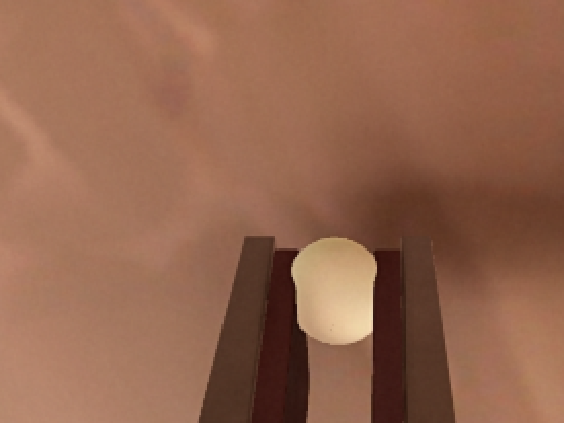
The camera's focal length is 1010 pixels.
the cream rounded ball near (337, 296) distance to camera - 109 mm
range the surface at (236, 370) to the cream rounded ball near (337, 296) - 14 mm
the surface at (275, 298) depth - 110 mm
